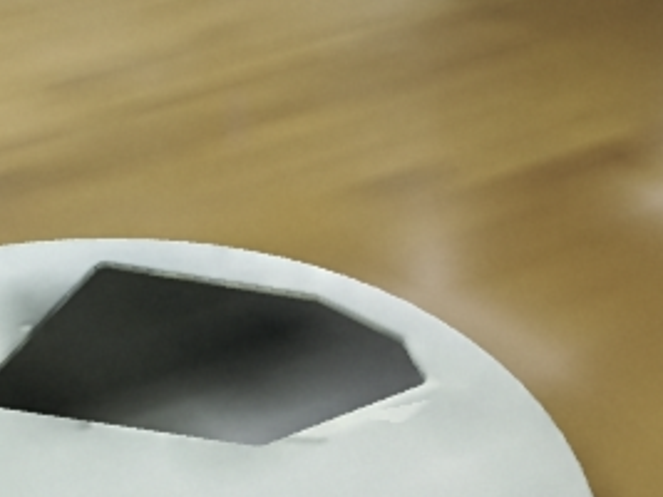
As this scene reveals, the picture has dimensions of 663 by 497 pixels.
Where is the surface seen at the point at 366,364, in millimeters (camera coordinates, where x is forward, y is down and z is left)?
(128, 10, -3)

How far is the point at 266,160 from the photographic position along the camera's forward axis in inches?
6.72

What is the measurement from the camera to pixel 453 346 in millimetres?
129

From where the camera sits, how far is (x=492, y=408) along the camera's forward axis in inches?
4.75

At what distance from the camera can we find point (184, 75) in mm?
196

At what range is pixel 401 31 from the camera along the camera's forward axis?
208 millimetres

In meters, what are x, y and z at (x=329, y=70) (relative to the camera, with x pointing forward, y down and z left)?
(0.195, -0.025, 0.000)

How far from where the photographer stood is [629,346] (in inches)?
5.23

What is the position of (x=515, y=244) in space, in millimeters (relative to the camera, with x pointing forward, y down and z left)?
(150, 0, -19)

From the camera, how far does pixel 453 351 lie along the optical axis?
0.129 m

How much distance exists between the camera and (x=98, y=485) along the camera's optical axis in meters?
0.112

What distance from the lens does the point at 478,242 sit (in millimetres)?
151
